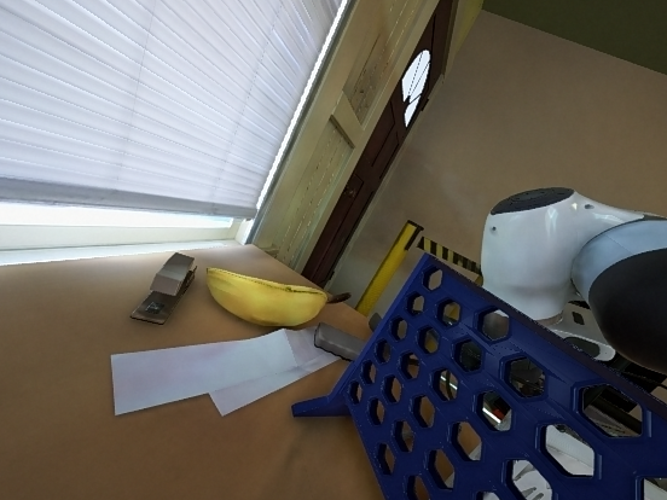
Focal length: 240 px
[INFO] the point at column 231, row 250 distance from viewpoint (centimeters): 62.8
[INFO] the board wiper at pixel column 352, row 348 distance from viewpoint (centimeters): 43.1
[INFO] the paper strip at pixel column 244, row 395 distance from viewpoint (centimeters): 27.9
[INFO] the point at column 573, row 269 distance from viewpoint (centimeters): 24.0
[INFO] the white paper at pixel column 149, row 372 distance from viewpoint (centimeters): 25.7
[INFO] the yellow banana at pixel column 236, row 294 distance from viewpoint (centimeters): 39.8
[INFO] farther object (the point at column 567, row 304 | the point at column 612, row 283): point at column 567, row 304
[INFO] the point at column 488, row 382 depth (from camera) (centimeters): 16.0
